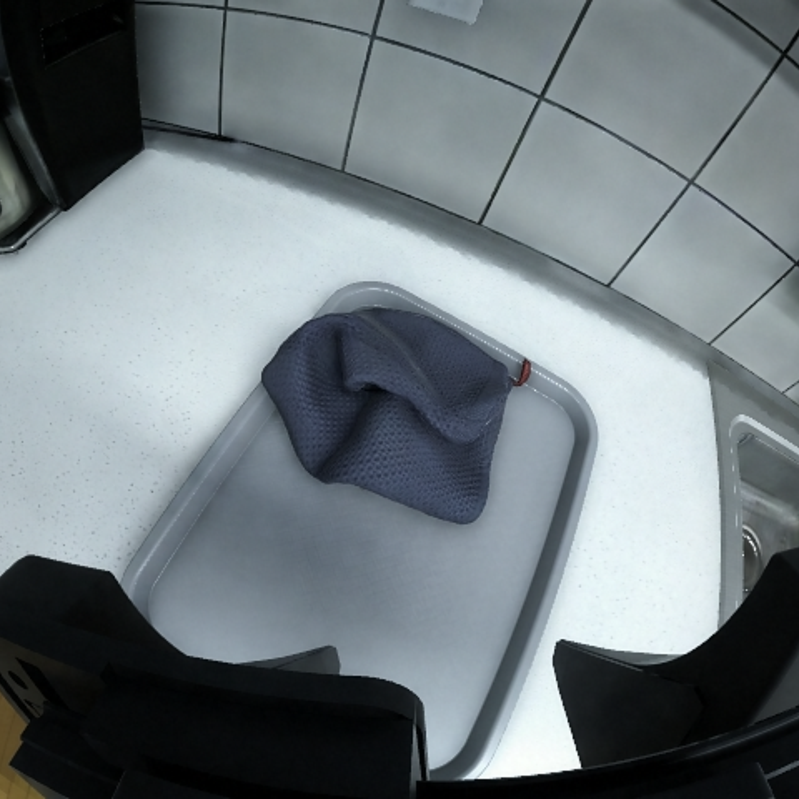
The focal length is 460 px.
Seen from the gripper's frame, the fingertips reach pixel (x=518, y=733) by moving 7.0 centimeters to the right, 22.7 centimeters down and 9.7 centimeters forward.
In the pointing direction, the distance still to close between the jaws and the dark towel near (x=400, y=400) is 24.5 centimeters.
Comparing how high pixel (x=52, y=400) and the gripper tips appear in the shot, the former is higher.
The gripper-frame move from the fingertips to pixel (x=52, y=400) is 34.6 centimeters to the left, 2.0 centimeters up and 19.1 centimeters forward.
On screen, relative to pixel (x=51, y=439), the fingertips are lower.
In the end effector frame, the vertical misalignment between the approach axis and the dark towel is 0.7 centimeters up.
